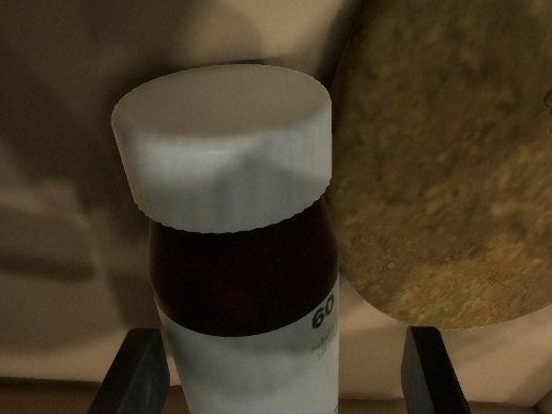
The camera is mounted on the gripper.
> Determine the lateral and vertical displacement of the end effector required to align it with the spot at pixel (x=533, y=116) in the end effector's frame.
right 0.077 m / up 0.047 m
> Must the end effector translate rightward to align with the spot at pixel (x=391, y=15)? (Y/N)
Y
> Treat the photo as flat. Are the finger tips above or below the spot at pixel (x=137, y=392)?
above
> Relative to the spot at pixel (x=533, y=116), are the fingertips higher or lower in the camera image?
lower
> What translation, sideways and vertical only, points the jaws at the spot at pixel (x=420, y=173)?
right 0.041 m / up 0.032 m
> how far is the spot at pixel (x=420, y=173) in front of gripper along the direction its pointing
0.038 m
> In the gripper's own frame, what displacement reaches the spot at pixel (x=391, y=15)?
right 0.026 m / up 0.079 m / forward 0.026 m
